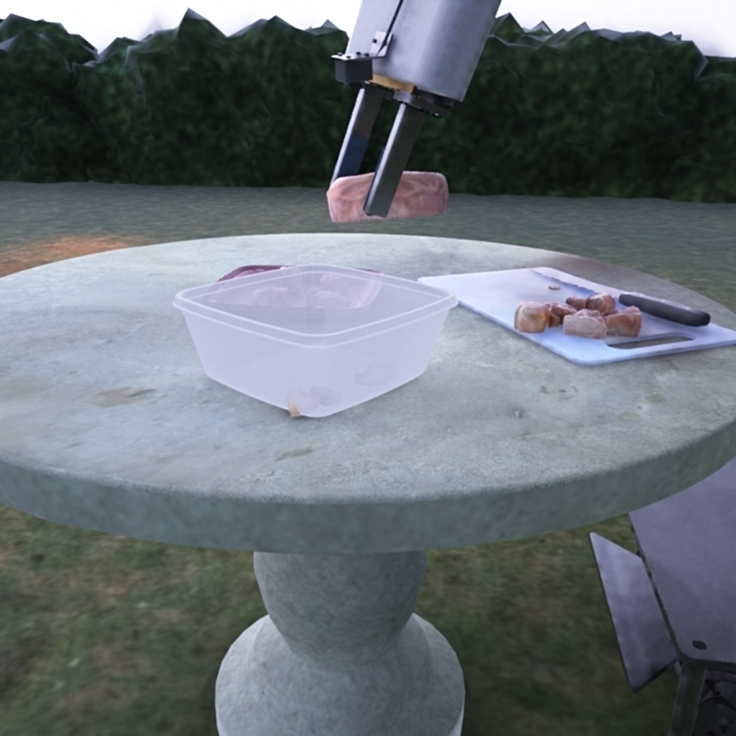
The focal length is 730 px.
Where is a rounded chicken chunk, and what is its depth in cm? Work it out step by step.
Position in the image: (539, 318)
Edges: (536, 302), (536, 333)
Apparent span = 333 − 302 = 31 px
Actual span ≈ 2.9 cm
Depth = focal length × actual span / apparent span = 730 × 2.9 / 31 = 68.3 cm
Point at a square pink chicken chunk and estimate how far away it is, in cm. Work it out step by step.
Position in the image: (592, 328)
Edges: (562, 321), (605, 325)
Apparent span = √((605 − 562)² + (325 − 321)²) = 43 px
Actual span ≈ 3.7 cm
Depth = focal length × actual span / apparent span = 730 × 3.7 / 43 = 62.8 cm
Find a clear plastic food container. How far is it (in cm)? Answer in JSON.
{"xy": [339, 315], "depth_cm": 62.5}
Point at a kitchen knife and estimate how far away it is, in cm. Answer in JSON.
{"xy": [693, 315], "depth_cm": 66.6}
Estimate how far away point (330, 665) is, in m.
0.853
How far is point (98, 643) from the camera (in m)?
1.062
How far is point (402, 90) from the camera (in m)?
0.565
